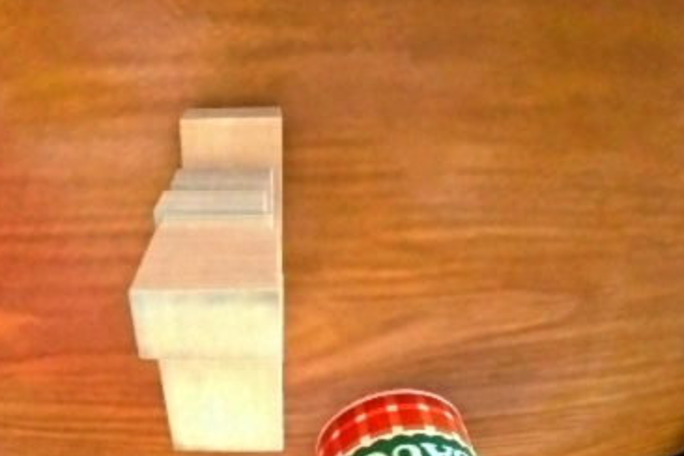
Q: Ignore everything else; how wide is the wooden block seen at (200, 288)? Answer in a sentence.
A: The span of the wooden block seen at (200, 288) from edge to edge is 2.9 centimetres.
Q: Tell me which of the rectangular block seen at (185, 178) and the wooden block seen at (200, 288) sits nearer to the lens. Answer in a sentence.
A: Between the rectangular block seen at (185, 178) and the wooden block seen at (200, 288), the lens is nearest to the wooden block.
